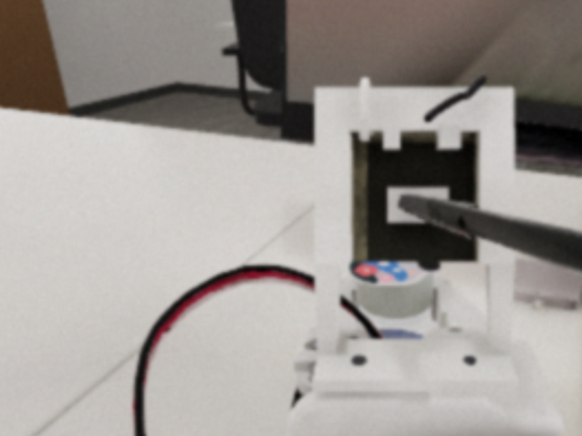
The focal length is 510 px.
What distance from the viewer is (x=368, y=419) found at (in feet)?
0.39

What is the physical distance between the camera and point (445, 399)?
0.12 m

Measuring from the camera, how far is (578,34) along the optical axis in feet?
0.92

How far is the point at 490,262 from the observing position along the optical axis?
0.367ft

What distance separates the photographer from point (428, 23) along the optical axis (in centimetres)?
32.8

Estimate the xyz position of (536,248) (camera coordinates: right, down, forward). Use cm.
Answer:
(3.0, 0.3, 5.4)

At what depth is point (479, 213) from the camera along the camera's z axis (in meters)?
0.07

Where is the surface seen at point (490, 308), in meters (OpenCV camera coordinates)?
(0.051, 0.021, 0.116)

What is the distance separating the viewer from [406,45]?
34.0 centimetres

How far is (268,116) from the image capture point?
1.89 m

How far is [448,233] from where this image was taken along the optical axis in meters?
0.12
